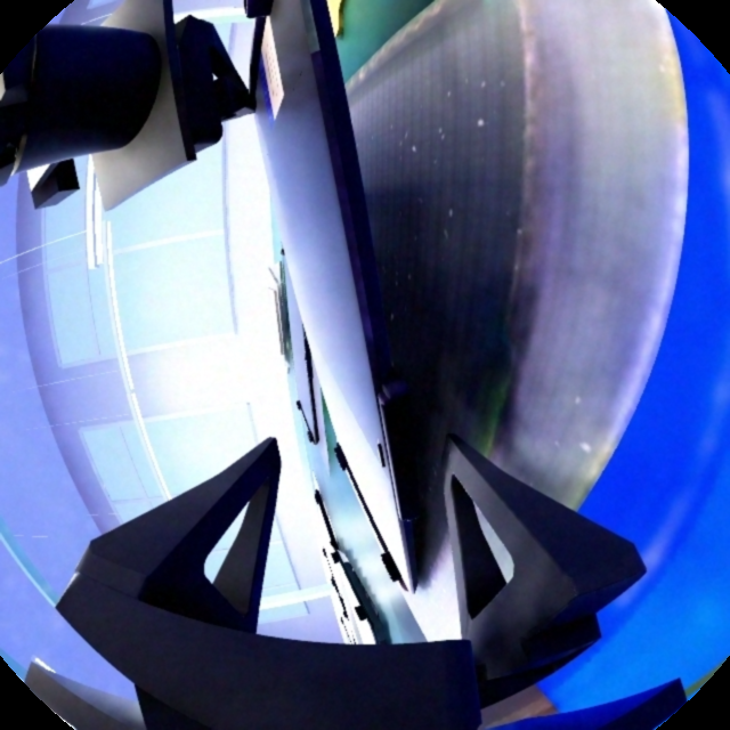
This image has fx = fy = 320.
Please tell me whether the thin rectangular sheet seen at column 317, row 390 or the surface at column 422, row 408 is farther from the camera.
the thin rectangular sheet seen at column 317, row 390

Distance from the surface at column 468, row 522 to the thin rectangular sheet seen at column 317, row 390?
408 mm

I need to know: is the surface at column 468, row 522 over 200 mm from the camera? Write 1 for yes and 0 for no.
0

